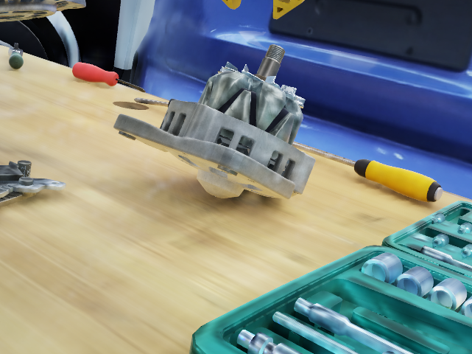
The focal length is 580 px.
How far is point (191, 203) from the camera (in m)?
0.49
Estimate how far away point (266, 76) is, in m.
0.52
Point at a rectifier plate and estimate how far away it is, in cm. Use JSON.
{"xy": [13, 175], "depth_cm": 42.5}
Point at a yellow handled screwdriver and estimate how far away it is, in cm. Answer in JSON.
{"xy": [406, 180], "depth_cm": 63.0}
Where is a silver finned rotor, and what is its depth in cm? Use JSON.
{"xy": [270, 79], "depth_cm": 49.2}
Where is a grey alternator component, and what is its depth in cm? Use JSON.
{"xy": [246, 127], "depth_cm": 45.2}
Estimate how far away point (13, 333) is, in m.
0.27
